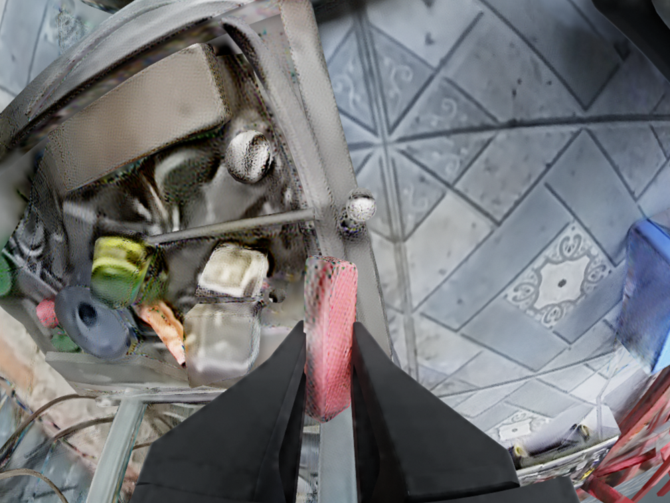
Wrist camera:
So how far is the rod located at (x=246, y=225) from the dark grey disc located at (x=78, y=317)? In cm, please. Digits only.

16.8

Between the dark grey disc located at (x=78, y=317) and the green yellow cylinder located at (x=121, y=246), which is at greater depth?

dark grey disc

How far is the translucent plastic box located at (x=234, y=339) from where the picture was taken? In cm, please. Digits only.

21.3

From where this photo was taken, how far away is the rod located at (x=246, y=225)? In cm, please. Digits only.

17.0

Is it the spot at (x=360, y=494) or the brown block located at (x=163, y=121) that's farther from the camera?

brown block located at (x=163, y=121)

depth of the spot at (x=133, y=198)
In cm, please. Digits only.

20.5

